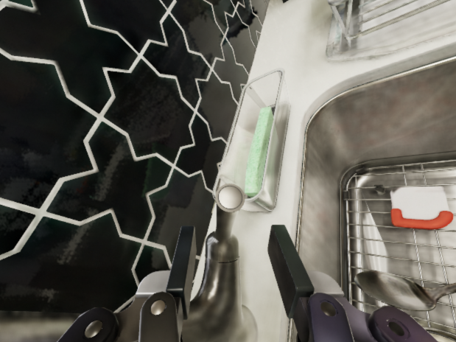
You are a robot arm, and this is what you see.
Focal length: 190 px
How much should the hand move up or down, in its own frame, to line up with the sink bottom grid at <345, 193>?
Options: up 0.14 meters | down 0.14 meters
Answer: down 0.14 meters
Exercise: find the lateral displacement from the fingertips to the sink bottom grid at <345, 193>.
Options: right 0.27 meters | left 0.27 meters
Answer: right 0.27 meters
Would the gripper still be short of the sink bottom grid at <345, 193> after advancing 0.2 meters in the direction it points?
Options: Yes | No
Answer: Yes
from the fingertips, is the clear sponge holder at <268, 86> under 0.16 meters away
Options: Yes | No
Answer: No
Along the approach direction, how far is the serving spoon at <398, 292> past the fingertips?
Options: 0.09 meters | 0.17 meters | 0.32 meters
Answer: 0.09 meters
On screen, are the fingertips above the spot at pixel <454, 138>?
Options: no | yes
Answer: no
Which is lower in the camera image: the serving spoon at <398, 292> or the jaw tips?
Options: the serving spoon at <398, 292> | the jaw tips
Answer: the serving spoon at <398, 292>
